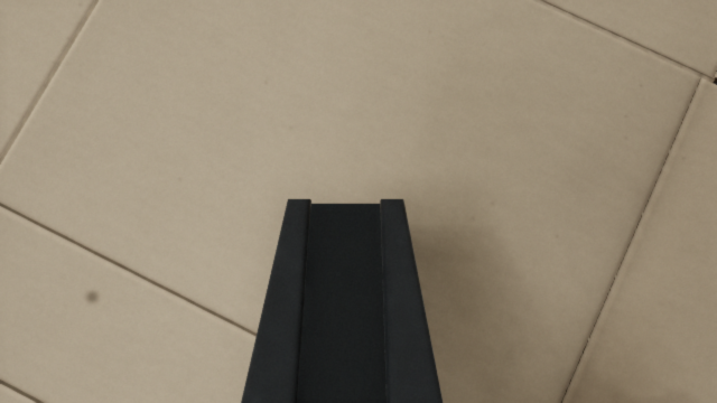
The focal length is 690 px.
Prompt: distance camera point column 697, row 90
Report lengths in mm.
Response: About 200 millimeters

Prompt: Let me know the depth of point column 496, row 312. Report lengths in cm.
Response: About 18.9 centimeters

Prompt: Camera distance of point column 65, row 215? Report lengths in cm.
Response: About 19.3 centimeters

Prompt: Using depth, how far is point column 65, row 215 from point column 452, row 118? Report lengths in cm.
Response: About 11.2 centimeters

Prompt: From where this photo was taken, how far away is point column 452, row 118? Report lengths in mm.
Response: About 199 millimeters

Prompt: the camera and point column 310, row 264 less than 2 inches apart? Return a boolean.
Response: False

